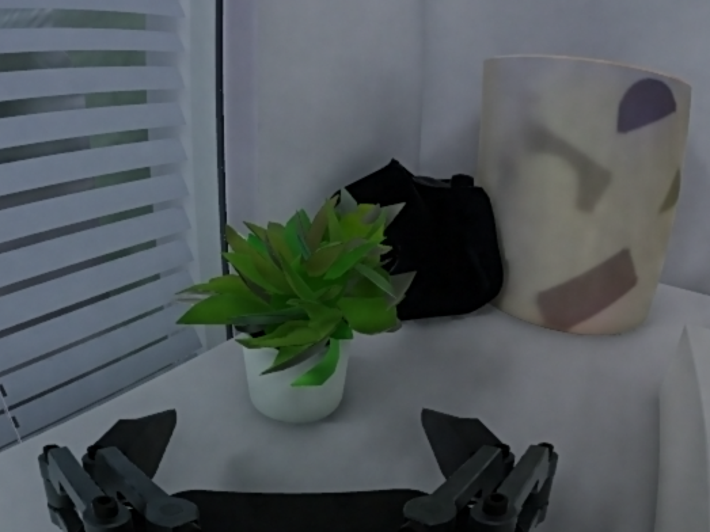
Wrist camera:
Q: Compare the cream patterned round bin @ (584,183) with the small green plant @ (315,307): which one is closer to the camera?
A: The small green plant
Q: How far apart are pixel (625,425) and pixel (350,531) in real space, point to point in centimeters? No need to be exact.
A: Approx. 20 cm
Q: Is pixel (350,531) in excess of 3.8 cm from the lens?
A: Yes
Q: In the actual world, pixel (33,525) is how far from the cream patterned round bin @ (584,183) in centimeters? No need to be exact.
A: Approx. 35 cm
